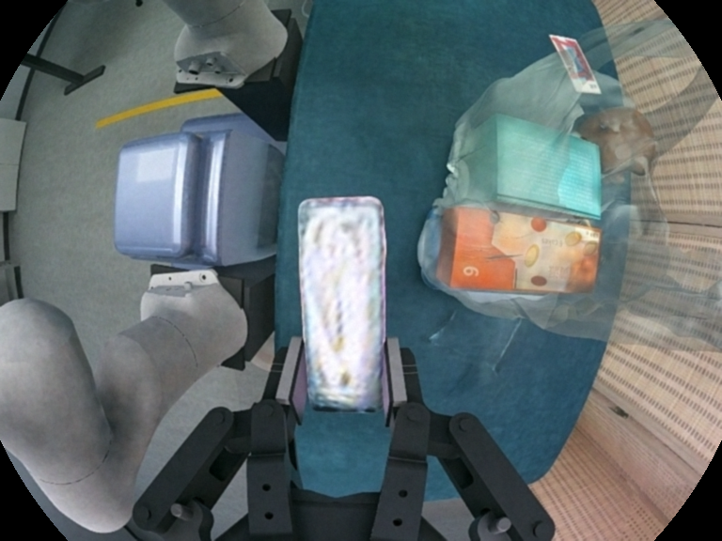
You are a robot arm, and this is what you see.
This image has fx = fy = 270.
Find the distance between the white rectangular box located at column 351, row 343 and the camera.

11.6 cm

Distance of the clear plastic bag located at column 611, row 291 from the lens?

11.6 cm

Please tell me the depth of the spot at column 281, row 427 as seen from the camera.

8.1 cm

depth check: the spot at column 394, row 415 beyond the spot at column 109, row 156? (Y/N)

N

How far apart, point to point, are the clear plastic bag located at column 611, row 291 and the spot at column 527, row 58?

50.3 cm

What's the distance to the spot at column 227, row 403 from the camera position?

132.0 cm

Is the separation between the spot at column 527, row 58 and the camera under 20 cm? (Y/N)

N

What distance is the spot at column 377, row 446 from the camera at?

48.1 cm

